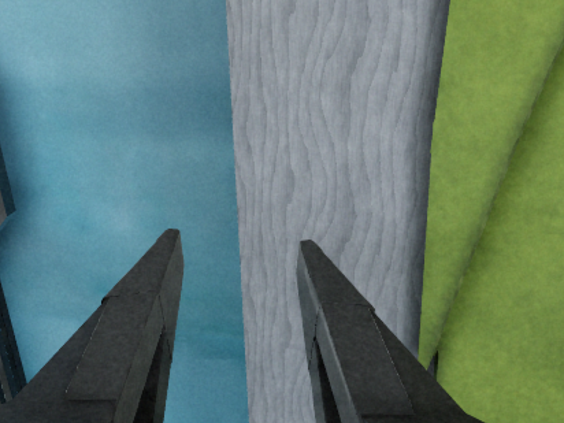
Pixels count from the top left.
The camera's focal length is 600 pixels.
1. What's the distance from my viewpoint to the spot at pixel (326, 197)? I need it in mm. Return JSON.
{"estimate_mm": 210}
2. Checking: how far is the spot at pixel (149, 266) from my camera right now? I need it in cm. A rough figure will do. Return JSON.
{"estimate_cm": 14}
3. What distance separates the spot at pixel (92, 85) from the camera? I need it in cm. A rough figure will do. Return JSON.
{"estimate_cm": 33}
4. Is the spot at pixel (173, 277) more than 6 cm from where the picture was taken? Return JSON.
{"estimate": true}
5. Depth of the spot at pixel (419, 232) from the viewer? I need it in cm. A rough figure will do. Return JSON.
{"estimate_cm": 21}
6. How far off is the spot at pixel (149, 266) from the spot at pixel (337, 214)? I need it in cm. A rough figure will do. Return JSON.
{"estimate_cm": 9}
